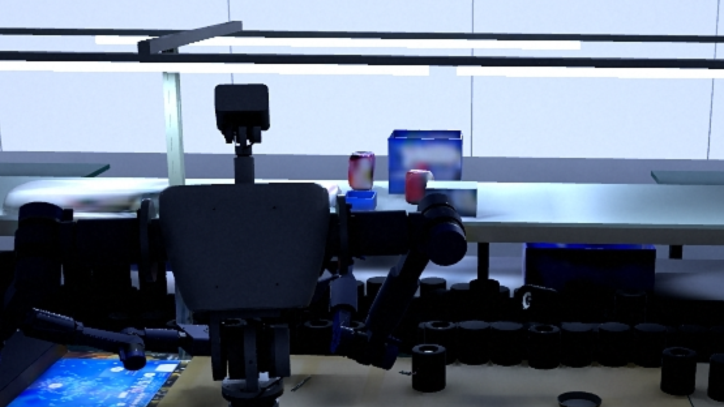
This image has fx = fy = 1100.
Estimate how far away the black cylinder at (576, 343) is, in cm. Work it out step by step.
Physical size ~ 12.7 cm
Edge pixels: (575, 367), (577, 322)
Size in the image = sqrt((577 - 575)**2 + (367 - 322)**2) = 45 px
Depth = focal length * physical size / size in the image = 1100 * 12.7 / 45 = 310.4 cm
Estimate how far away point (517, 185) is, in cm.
349.0
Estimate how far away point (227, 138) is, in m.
2.213
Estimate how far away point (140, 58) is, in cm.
266.4
